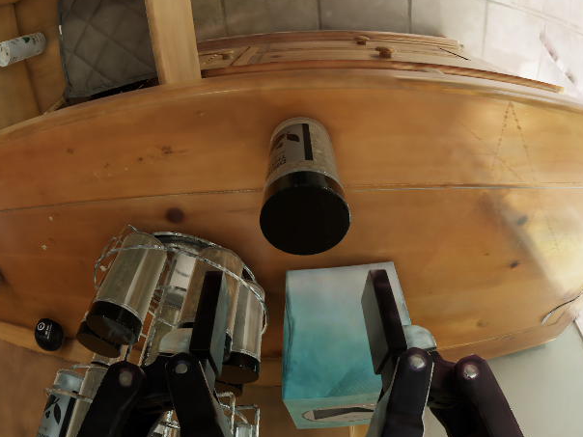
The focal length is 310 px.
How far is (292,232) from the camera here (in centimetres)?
15.1

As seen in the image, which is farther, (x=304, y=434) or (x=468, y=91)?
(x=304, y=434)

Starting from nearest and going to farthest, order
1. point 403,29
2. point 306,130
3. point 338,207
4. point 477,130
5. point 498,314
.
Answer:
point 338,207 → point 306,130 → point 477,130 → point 498,314 → point 403,29

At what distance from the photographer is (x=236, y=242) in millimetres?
278

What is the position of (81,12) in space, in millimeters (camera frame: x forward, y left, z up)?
(317, 317, 314)

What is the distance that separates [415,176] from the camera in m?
0.233

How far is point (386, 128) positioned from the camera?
0.209 meters

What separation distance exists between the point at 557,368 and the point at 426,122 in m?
0.675

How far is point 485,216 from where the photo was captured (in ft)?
0.850

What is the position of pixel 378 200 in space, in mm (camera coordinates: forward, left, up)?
(249, -72, 15)

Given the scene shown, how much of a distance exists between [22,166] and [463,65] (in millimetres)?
729

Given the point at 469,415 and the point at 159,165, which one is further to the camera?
the point at 159,165

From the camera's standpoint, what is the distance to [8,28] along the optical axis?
0.961 ft

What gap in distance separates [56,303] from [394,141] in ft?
1.635

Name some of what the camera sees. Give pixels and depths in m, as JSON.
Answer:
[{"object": "wire spice rack", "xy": [182, 247], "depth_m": 0.262}]

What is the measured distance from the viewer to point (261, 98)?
196 mm

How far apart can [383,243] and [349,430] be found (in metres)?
0.267

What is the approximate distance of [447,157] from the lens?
0.728 feet
